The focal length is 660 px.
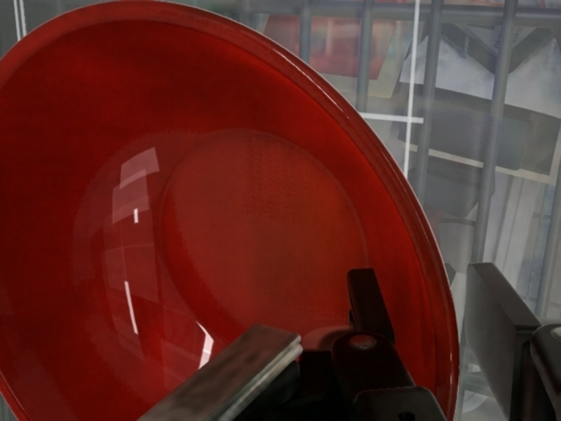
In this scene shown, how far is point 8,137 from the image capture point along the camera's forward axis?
0.639 feet

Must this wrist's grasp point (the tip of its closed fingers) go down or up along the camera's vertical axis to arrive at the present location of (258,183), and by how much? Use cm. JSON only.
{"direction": "up", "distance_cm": 3.2}

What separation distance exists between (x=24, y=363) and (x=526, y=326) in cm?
16.3

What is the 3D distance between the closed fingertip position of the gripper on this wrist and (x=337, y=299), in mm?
45

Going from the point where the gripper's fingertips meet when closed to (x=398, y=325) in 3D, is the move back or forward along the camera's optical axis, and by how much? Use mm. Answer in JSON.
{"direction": "forward", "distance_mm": 21}

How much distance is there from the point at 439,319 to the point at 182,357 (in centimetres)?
12.7

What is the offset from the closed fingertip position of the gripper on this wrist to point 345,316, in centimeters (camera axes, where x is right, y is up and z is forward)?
(-1.6, -1.0, 4.1)

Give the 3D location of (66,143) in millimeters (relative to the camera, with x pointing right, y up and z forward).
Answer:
(-68, 21, 209)

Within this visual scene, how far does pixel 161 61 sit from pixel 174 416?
11.3 cm

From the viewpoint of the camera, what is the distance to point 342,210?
200mm

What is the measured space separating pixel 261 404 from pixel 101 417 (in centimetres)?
13.2

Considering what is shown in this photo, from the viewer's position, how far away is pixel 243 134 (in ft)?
0.685

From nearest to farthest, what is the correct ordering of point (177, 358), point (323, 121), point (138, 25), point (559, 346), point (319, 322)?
point (559, 346) < point (138, 25) < point (323, 121) < point (319, 322) < point (177, 358)

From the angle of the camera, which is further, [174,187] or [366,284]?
[174,187]

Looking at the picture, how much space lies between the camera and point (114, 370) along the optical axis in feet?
0.762

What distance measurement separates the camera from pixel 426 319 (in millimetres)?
158

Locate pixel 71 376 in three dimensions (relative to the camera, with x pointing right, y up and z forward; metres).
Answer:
(-0.072, -0.057, 0.225)

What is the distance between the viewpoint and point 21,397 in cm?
21.5

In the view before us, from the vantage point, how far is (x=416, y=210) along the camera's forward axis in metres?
0.131

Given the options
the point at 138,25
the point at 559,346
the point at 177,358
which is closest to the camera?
the point at 559,346

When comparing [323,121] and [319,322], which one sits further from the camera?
[319,322]

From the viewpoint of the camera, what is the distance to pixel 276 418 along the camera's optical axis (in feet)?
0.377

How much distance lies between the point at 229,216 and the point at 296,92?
61 mm

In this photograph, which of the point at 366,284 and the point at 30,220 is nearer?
the point at 366,284

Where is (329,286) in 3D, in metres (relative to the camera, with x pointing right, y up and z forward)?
(0.016, -0.024, 0.209)

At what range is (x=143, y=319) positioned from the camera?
0.239 m

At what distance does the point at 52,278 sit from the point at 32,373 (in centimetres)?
3.2
